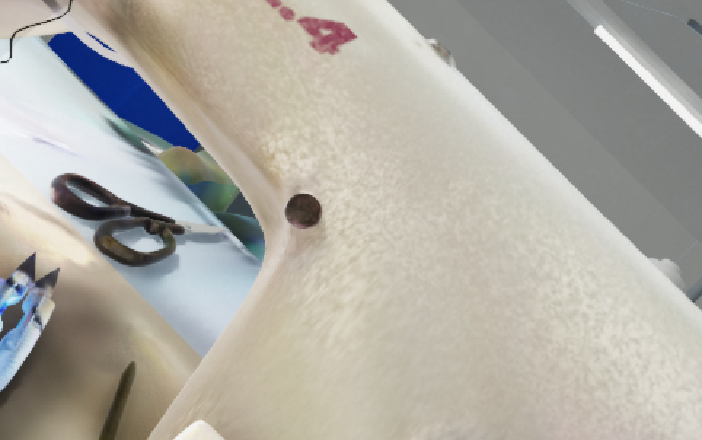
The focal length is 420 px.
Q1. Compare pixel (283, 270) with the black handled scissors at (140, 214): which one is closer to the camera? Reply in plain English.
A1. Pixel (283, 270) is closest.

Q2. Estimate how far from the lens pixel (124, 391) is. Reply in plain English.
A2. 0.222 m from the camera.

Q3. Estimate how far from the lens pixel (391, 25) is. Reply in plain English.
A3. That's 0.166 m.

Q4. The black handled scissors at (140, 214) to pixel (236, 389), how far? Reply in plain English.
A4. Roughly 0.299 m in a straight line.

